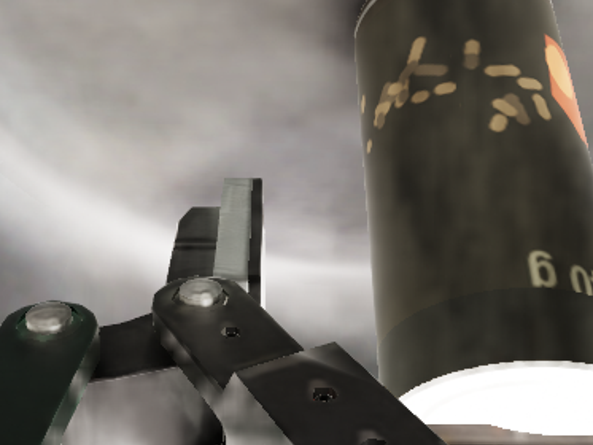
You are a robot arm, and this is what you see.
how far between pixel [293, 147] and pixel [24, 191]
Give it in mm. Leave out the unit. 68
From the camera, how far is the small black spice jar @ [477, 126] in mm? Leave out the unit. 162
Compare the depth of pixel [15, 391] and pixel [293, 147]; which is closer to the camera? pixel [15, 391]
whether pixel [145, 263] is farther from the viewer than pixel [527, 304] yes
Estimate, in the real 3D scene, the distance from the small black spice jar @ [477, 126] to pixel [527, 304]. Give it in mm. Leave out the unit. 34
What's the depth of pixel [585, 247] in this frame in mm? Leave out the unit. 152
Need depth of pixel [24, 191] from the camera. Give it in mm. Leave out the unit. 239
